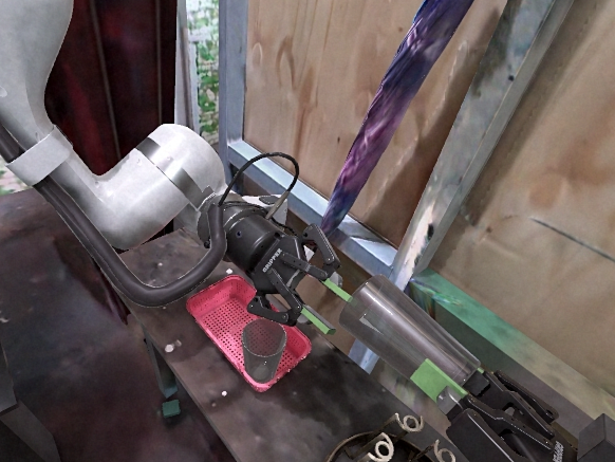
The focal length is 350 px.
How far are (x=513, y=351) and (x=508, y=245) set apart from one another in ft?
0.518

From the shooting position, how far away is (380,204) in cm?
69.6

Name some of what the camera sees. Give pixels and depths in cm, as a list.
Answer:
- purple umbrella (376, 128): 52.5 cm

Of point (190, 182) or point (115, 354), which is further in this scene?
point (115, 354)

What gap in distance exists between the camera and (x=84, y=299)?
123.2 cm

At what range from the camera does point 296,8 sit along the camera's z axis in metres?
0.686

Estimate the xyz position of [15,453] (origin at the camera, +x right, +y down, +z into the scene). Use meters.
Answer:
(-0.590, 0.448, 0.629)

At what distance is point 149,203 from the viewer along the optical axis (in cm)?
40.6

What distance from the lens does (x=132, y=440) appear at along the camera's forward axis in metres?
0.908

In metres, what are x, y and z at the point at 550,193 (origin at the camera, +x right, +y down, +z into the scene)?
(0.309, -0.046, 0.485)

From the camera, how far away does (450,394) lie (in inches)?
11.35

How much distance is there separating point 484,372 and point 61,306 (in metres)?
1.379

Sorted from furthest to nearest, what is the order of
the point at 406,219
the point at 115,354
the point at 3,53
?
1. the point at 115,354
2. the point at 406,219
3. the point at 3,53

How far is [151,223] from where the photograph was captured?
418 millimetres

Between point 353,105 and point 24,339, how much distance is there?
4.139 feet

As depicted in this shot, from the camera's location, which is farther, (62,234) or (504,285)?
(62,234)

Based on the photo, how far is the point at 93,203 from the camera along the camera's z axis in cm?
37.7

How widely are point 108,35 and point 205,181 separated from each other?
0.451 metres
